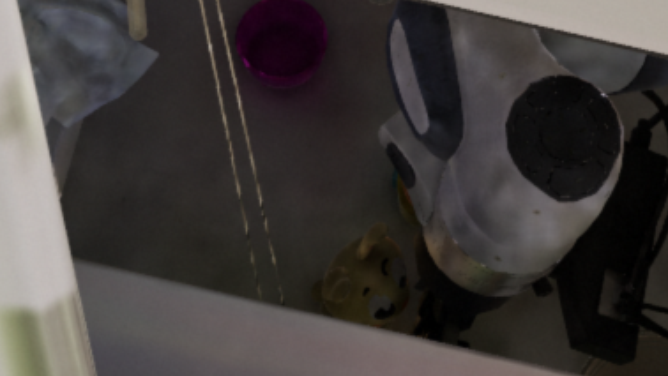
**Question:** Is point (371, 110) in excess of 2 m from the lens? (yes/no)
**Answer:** yes

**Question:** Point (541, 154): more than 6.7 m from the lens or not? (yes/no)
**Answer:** no

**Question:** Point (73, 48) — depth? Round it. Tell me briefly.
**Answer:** 3.1 m.

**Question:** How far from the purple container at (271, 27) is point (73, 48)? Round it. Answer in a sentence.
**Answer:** That's roughly 0.3 m.

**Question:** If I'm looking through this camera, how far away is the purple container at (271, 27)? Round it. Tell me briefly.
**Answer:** Somewhere near 3.4 m.

